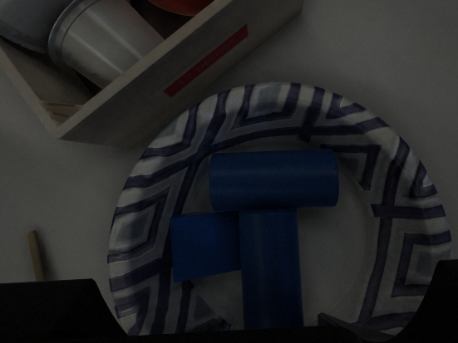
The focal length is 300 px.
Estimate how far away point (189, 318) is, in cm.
14.7
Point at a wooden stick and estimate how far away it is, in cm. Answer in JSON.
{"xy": [34, 242], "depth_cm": 16.6}
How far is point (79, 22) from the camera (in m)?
0.130
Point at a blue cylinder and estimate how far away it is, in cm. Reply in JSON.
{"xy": [281, 307], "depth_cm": 13.4}
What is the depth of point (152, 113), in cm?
15.1
